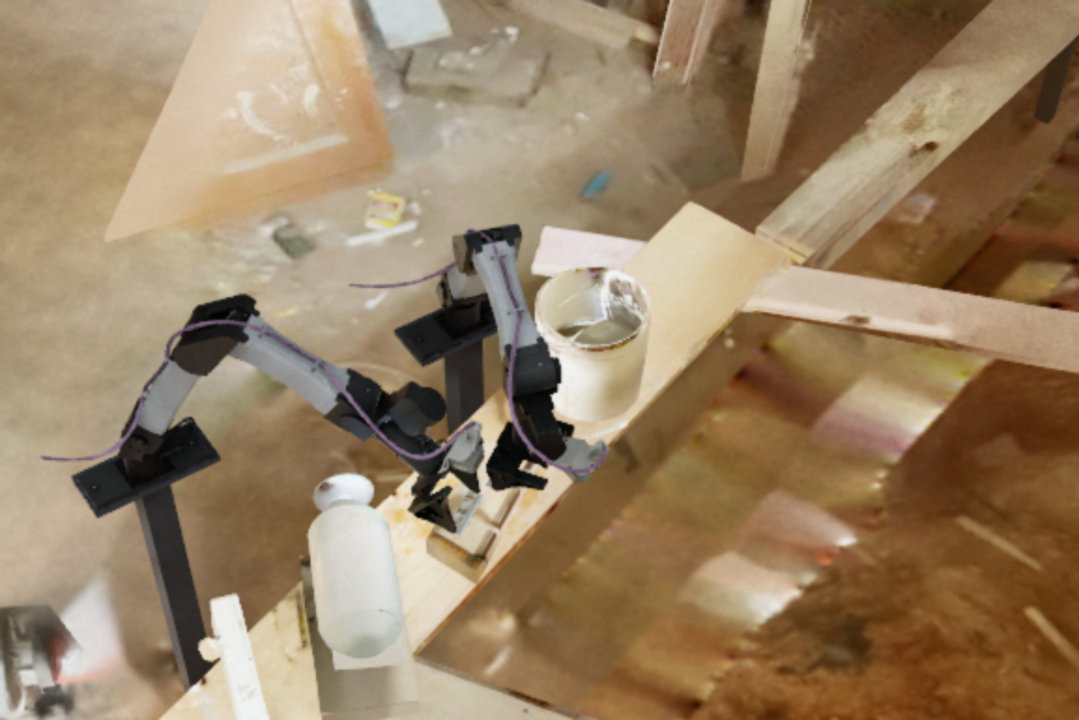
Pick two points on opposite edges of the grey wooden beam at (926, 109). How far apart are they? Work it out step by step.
Physical size ≈ 17.8 cm
Opposite edges: (903, 84), (959, 144)
Apparent size = √((959 - 903)² + (144 - 84)²) = 82 px
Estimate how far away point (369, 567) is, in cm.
264.9
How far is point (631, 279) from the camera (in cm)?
311.8
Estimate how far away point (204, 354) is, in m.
2.74
